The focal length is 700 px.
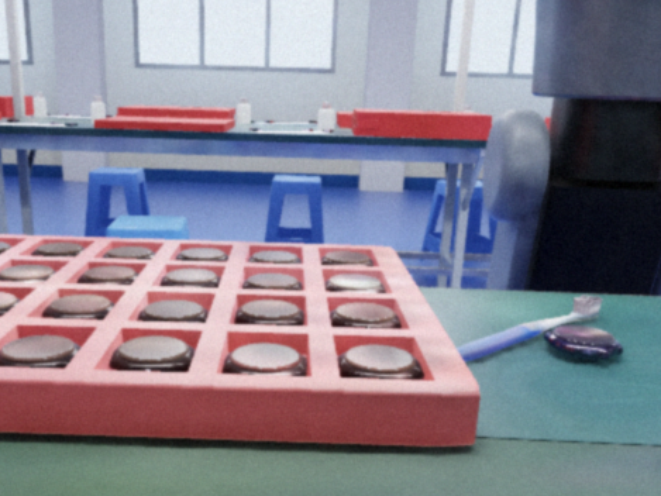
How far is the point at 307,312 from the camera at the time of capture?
474 mm

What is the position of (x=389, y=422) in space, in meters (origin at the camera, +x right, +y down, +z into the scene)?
(0.030, 0.090, 0.357)

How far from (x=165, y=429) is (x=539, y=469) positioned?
0.190 metres

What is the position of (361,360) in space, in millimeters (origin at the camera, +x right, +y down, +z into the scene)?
(17, 64, 395)

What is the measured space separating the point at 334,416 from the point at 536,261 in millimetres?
624

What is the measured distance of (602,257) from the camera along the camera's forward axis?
909 millimetres

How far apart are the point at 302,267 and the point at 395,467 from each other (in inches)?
10.74

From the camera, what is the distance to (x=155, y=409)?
1.142ft

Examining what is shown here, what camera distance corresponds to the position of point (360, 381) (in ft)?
1.198

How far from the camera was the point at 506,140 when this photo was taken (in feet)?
2.879

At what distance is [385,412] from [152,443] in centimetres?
12.1

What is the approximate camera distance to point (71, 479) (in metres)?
0.312

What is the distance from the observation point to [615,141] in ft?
2.824

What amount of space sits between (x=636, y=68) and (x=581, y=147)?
104mm

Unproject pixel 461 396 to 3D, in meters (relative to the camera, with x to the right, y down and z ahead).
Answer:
(0.066, 0.077, 0.357)

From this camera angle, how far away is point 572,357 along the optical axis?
1.655ft

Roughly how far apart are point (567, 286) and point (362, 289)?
0.476m

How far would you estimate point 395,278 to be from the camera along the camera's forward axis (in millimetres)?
572
